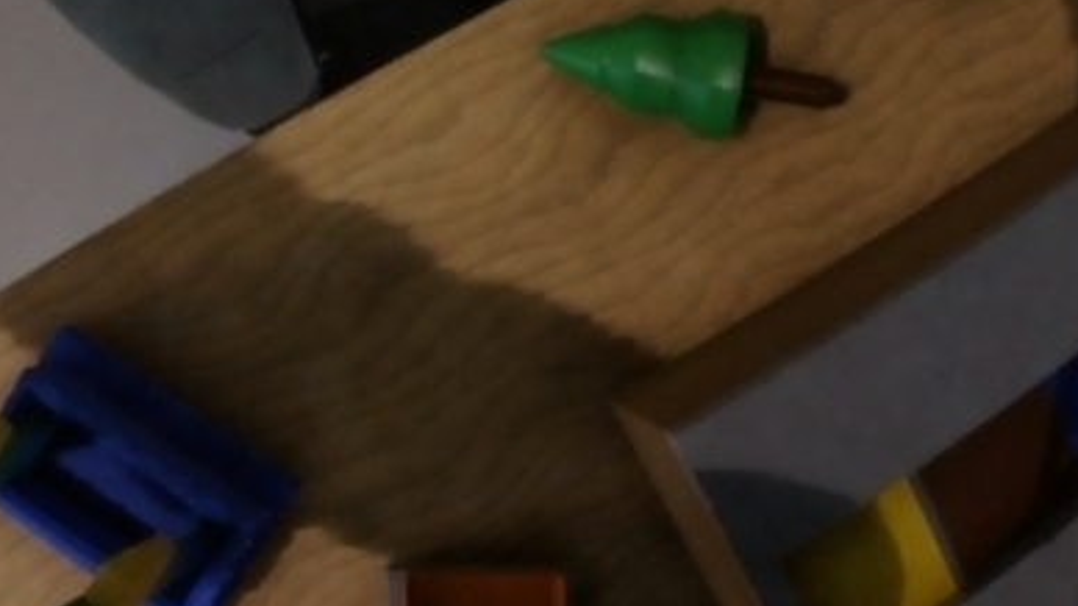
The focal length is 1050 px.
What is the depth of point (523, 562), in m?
0.235
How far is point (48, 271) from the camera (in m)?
0.233
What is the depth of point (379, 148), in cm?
23.9
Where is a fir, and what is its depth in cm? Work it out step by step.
Pixel: (659, 56)
Opposite edges: (691, 19), (695, 138)
Span in pixels = √((695 - 691)² + (138 - 19)²) = 119 px
Real span ≈ 2.6 cm
Distance = focal length · real span / span in pixels = 1050 · 2.6 / 119 = 22.9 cm
